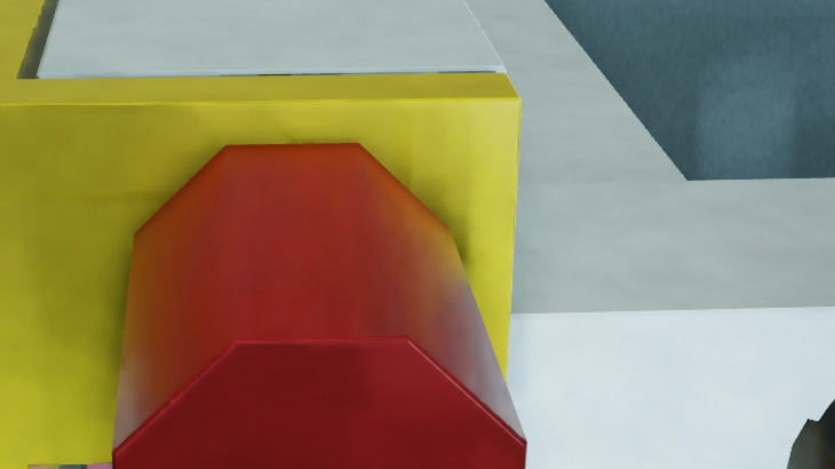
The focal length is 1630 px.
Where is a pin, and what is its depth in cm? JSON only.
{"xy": [276, 412], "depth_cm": 8.5}
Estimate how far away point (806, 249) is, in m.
0.137
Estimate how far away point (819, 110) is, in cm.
26.1
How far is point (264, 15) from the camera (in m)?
0.131
